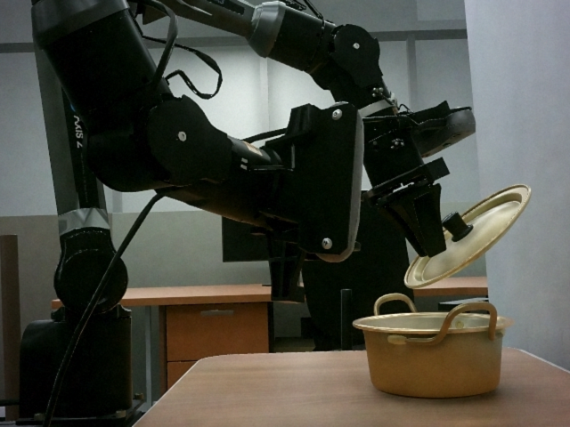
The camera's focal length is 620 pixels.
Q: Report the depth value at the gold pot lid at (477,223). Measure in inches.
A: 26.5 in, roughly.
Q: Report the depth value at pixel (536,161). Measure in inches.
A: 31.4 in, roughly.
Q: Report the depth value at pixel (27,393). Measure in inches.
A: 21.5 in, roughly.
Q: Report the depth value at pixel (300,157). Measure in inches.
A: 17.7 in, roughly.
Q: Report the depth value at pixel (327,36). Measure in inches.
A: 25.3 in, roughly.
